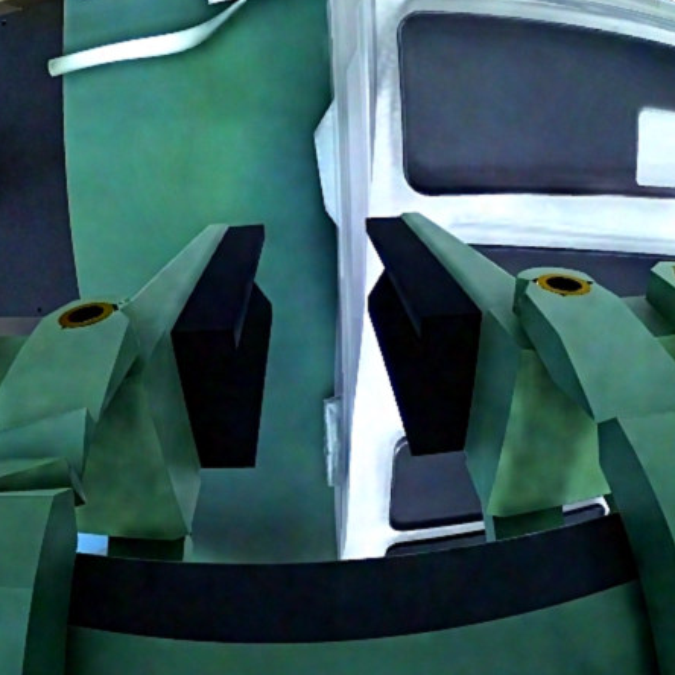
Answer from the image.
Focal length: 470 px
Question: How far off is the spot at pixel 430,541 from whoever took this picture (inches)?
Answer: Somewhere near 11.8 inches.

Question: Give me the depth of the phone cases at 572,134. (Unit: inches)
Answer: That's 7.5 inches.

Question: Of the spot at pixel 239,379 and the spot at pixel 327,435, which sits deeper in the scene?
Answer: Farther: the spot at pixel 327,435

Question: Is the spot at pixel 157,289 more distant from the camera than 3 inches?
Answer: No

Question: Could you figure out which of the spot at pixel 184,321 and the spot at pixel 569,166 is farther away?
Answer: The spot at pixel 569,166 is the more distant one.

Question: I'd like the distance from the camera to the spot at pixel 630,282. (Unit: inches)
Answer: Roughly 8.8 inches.

